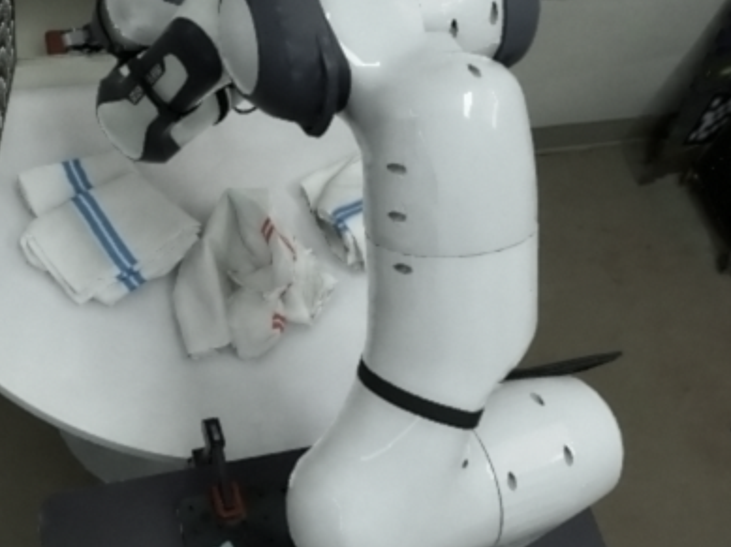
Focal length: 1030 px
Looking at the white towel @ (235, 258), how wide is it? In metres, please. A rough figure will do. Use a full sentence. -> Edge to edge, the white towel @ (235, 258) spans about 0.2 meters.
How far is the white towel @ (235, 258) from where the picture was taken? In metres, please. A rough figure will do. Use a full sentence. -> The white towel @ (235, 258) has a depth from the camera of 1.3 meters.
